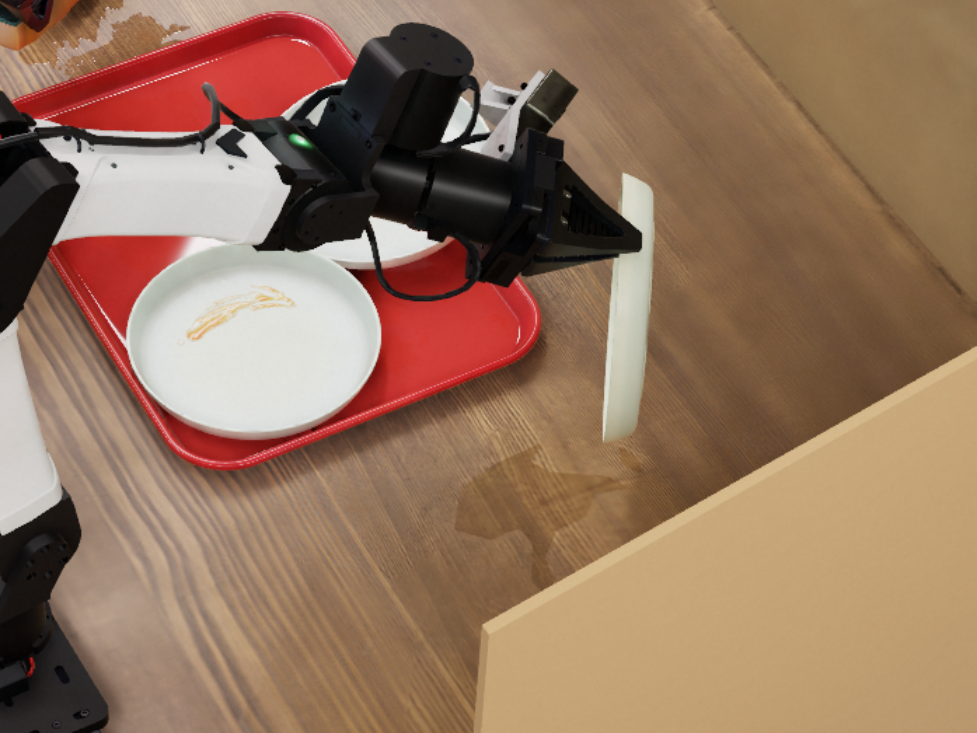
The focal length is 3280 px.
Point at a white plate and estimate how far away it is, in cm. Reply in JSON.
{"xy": [637, 310], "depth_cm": 214.2}
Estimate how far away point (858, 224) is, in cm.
249.6
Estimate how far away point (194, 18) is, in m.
2.621
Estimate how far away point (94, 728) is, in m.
2.150
